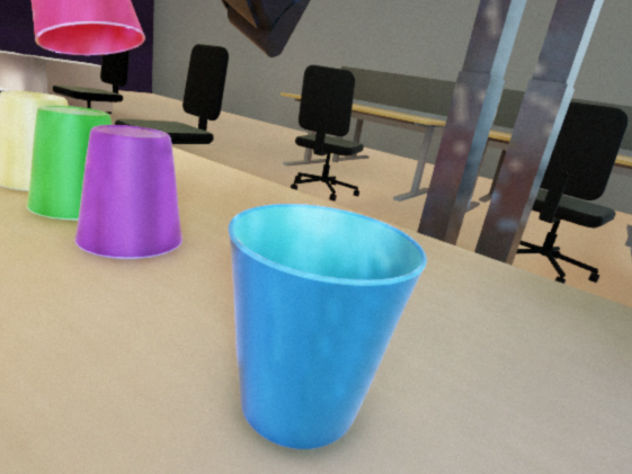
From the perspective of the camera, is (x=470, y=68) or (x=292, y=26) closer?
(x=470, y=68)

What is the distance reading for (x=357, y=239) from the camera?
0.191 m

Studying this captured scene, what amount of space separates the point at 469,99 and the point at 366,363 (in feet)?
1.722

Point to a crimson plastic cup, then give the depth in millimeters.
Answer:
(87, 19), 279 millimeters

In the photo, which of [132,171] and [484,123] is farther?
[484,123]

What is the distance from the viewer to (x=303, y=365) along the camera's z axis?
0.140 m

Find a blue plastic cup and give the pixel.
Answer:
(293, 309)

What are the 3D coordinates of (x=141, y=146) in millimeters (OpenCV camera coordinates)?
(-118, -61, 273)

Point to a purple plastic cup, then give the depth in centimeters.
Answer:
(147, 203), 28.4 centimeters

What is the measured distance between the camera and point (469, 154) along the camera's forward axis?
58.7 cm

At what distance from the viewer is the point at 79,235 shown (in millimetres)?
291

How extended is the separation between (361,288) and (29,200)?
0.331m

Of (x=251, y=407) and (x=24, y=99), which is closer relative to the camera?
(x=251, y=407)

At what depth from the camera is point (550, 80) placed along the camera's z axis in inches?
20.01

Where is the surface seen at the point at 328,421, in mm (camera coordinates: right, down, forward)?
(5, 71, 156)

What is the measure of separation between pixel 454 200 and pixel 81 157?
48.9 centimetres

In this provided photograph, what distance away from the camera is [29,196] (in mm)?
336

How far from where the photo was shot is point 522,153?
1.777ft

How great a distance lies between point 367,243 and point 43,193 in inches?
11.16

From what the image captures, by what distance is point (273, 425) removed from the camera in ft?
0.517
